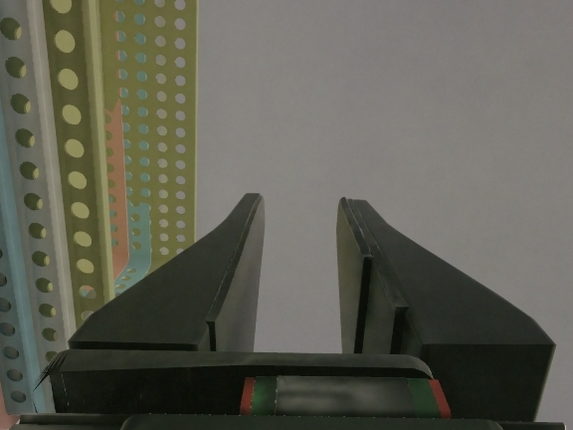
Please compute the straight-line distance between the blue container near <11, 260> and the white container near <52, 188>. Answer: 4.3 centimetres
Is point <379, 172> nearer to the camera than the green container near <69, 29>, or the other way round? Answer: the green container near <69, 29>
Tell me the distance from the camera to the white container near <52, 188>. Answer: 19.9 centimetres
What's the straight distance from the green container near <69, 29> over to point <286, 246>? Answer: 48.0 centimetres
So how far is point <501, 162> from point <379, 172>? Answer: 16.9 centimetres
